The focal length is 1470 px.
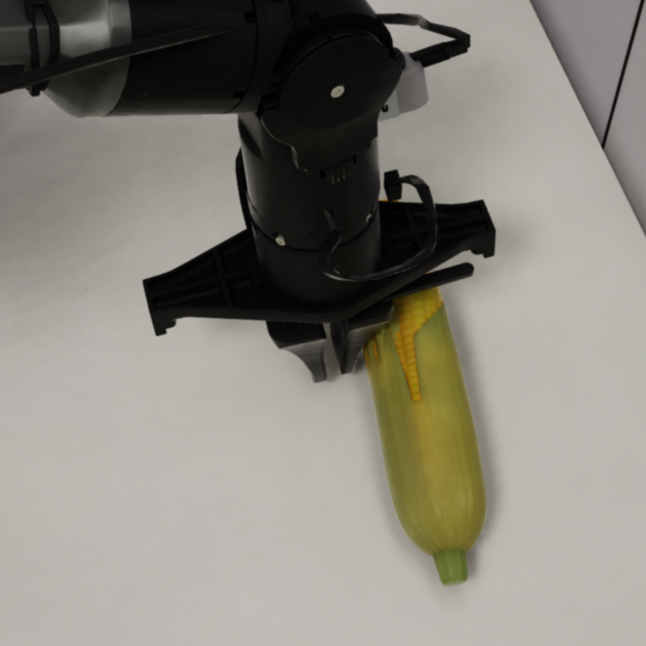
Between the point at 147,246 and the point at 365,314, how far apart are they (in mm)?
169

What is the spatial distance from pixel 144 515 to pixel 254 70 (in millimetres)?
286

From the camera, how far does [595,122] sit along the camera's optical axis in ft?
2.776

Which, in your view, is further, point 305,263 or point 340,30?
point 305,263

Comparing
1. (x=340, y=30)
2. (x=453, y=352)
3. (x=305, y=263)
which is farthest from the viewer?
(x=453, y=352)

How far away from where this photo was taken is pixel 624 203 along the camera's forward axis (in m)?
0.813

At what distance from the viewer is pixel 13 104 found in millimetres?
849

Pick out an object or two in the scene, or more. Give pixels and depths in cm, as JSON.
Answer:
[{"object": "corn cob", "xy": [443, 438], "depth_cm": 69.4}]

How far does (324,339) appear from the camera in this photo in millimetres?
688

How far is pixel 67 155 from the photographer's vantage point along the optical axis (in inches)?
32.77

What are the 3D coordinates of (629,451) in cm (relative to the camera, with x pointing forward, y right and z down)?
(74.5, 15.5, 6.5)

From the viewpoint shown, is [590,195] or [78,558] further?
[590,195]

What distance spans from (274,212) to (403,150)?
0.758ft

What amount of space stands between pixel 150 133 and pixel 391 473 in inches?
10.27

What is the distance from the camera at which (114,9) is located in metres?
0.488

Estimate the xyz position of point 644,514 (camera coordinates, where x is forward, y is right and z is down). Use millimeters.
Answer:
(730, 159, 95)

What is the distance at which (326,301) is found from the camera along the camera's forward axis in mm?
662

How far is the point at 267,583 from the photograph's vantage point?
715mm
